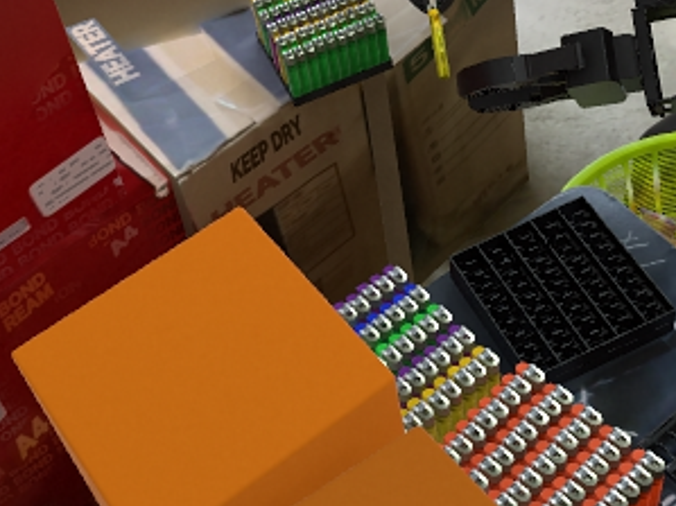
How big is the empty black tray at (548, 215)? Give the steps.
Actual size ≈ 12.6 cm
Opposite edges: (488, 323), (632, 255)
Size in the image = √((632 - 488)² + (323 - 255)²) = 159 px
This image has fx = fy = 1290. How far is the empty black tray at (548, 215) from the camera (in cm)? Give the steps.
Depth = focal length · actual size / size in the image = 1290 · 12.6 / 159 = 102.2 cm
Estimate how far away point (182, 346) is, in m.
0.660
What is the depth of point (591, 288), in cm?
97.7
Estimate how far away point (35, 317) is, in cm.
146.9
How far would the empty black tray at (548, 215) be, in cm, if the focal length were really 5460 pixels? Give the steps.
Depth = focal length · actual size / size in the image = 5460 · 12.6 / 159 = 432.7 cm
